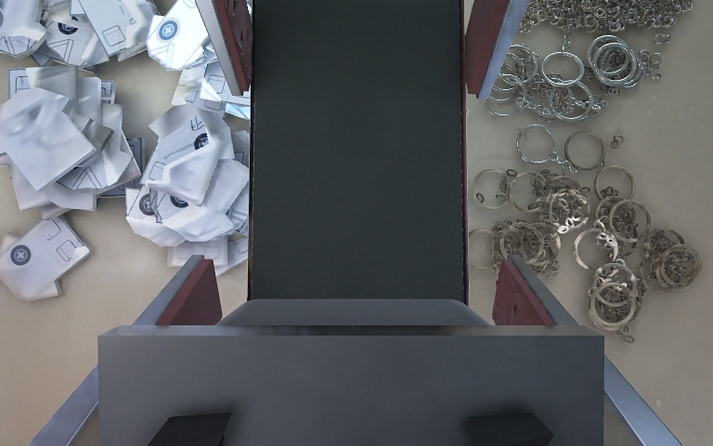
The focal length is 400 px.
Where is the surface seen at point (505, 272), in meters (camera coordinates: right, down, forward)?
(0.043, 0.014, 0.115)

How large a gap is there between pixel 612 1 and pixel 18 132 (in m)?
0.35

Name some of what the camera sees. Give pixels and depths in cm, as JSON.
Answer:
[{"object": "key ring", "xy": [587, 111], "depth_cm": 24.7}]

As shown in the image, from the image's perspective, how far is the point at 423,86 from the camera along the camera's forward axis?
0.433ft

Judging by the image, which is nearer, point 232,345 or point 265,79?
point 232,345

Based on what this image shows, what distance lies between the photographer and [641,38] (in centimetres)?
25.9

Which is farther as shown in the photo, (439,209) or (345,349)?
(439,209)

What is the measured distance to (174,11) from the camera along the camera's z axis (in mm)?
226

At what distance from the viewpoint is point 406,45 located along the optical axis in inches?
5.23

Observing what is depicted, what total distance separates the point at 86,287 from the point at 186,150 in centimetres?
11.1

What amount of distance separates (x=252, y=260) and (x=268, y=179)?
0.087ft

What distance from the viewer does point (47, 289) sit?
0.24m

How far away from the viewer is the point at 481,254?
24.9 cm

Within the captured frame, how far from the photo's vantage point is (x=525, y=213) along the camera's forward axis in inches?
9.87

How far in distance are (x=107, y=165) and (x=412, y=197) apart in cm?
18.3

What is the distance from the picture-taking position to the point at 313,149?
0.13m

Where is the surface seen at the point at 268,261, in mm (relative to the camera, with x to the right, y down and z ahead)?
(-28, 12, 128)

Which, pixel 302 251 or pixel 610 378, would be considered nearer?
pixel 610 378
